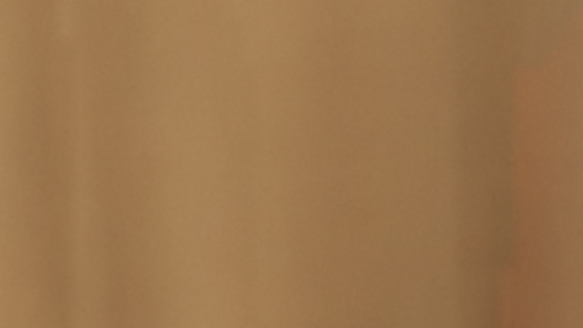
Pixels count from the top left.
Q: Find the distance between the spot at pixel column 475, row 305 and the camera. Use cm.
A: The depth is 6.0 cm.
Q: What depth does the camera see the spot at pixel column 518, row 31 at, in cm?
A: Close to 5.6 cm.
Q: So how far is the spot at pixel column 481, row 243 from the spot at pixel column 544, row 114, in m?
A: Roughly 0.006 m in a straight line.
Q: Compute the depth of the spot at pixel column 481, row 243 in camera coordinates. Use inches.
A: The spot at pixel column 481, row 243 sits about 2.3 in away.
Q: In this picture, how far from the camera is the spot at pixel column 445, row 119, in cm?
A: Somewhere near 5.8 cm.
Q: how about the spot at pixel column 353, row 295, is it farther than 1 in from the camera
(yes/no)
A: Yes
